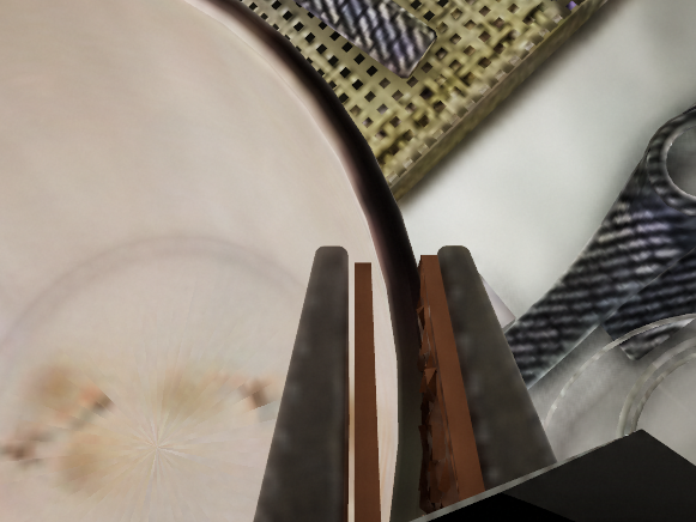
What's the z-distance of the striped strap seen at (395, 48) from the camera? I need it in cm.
29.2cm
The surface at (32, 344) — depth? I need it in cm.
19.7cm
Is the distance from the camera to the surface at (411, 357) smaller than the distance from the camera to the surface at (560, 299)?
yes
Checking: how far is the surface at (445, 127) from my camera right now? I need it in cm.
28.8cm
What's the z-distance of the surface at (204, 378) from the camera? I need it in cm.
18.3cm
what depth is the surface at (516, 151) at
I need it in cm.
29.2cm
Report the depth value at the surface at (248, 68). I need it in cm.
12.2cm
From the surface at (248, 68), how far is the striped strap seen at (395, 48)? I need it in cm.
17.9cm
